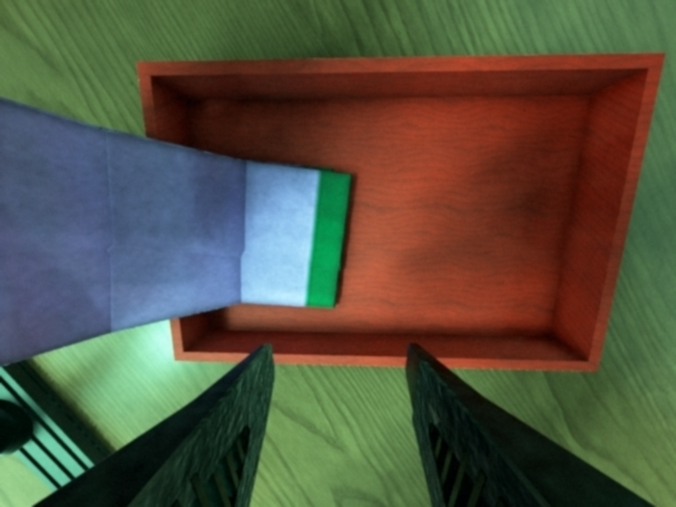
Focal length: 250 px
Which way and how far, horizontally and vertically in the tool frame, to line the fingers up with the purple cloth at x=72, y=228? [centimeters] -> Move the gripper 14.0 cm left and 3.3 cm up.
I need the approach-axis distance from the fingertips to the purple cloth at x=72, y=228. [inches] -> Estimated 2.2 in.
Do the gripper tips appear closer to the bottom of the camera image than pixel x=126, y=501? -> No.
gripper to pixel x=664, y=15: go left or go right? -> Right, no doubt.
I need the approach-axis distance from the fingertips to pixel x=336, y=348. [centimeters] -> Still 8.0 cm.
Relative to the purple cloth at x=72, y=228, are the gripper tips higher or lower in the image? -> In the image, the gripper tips appear lower than the purple cloth at x=72, y=228.
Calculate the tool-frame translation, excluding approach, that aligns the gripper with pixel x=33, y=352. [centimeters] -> To line the gripper up with pixel x=33, y=352 in its own frame, it should move 15.3 cm left and 2.3 cm down.
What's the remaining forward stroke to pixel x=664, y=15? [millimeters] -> Around 152 mm forward.
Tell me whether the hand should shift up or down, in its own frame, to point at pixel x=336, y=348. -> In the gripper's frame, the vertical direction toward pixel x=336, y=348 is down.
